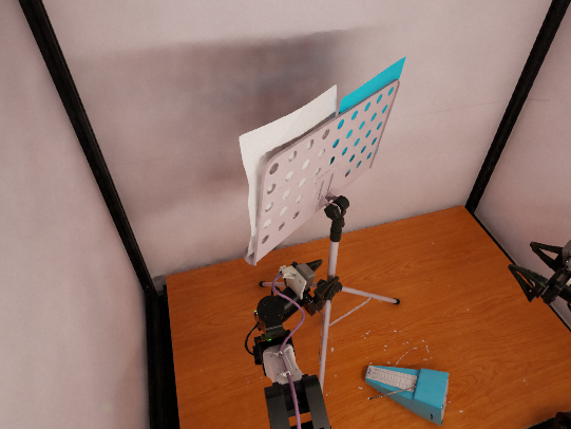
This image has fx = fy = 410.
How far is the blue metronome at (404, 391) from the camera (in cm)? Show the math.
Actual span ≈ 18.9 cm
Edge pixels: (371, 386), (446, 399)
Span in the image = sqrt((446 - 371)^2 + (399 - 386)^2) = 76 px
Depth = focal length * actual span / span in the image = 410 * 18.9 / 76 = 102.0 cm
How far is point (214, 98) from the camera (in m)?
0.983
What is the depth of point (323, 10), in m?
0.919
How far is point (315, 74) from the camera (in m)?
1.021
